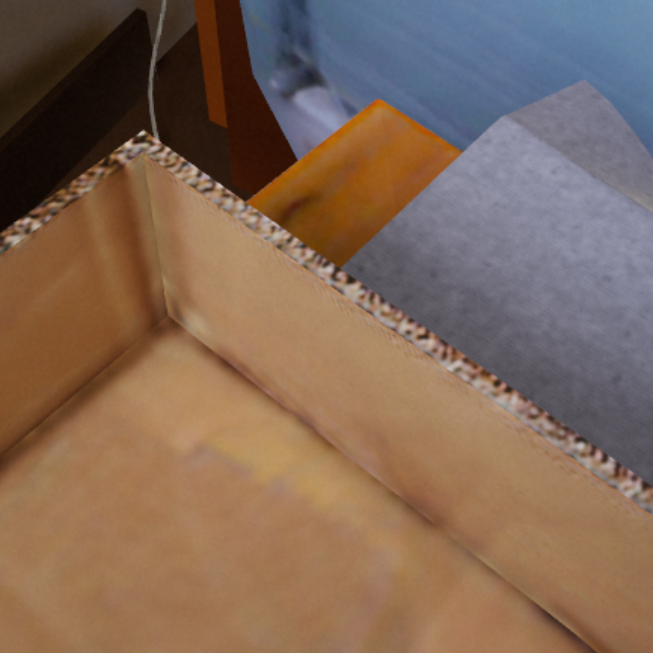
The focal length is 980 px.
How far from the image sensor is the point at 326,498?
22.4 centimetres

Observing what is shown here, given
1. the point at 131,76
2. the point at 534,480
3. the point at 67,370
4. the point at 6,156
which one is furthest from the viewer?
the point at 131,76

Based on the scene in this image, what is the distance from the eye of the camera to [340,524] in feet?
0.724

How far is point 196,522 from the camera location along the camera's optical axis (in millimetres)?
222

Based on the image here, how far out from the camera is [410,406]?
0.639ft

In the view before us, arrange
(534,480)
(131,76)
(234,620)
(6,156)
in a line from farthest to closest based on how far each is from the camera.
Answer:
(131,76) → (6,156) → (234,620) → (534,480)

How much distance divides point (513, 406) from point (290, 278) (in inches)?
2.09

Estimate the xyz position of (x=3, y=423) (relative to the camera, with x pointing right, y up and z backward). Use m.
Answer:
(-0.075, -0.022, -0.226)

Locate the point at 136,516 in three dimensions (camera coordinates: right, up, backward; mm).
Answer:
(-44, -44, -223)

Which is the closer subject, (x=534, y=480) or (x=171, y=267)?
(x=534, y=480)

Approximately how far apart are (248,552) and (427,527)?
4.1 cm

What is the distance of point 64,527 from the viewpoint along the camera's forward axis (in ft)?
0.728

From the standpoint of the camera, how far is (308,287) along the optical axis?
19.5 cm

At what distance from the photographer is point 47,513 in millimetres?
224

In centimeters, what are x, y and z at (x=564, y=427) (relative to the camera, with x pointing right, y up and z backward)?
(4.1, -1.8, -16.9)

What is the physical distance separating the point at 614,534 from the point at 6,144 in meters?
0.878

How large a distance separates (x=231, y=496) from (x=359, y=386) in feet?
0.146

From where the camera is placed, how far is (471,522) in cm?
20.7

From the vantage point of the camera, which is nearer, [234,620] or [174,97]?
[234,620]

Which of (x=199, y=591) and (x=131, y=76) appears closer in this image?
(x=199, y=591)

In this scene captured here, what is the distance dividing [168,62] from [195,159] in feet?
0.510

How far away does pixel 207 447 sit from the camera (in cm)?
23.3

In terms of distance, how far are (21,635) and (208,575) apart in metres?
0.042
